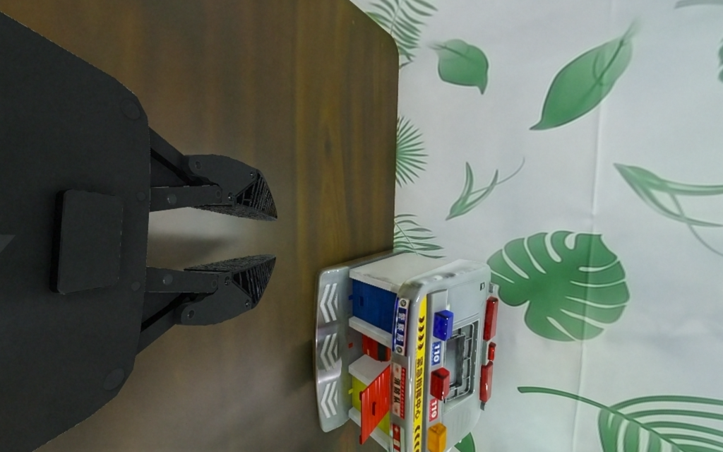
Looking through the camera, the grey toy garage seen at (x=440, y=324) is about 0.263 metres away.
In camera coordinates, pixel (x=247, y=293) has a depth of 0.141 metres.
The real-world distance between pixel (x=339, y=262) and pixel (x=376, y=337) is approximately 0.108 metres.
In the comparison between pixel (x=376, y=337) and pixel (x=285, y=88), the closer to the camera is pixel (x=285, y=88).
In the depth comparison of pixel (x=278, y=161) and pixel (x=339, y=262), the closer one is pixel (x=278, y=161).
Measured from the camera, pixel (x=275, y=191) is 0.266 metres away.
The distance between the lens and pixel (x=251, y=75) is 0.238 metres.
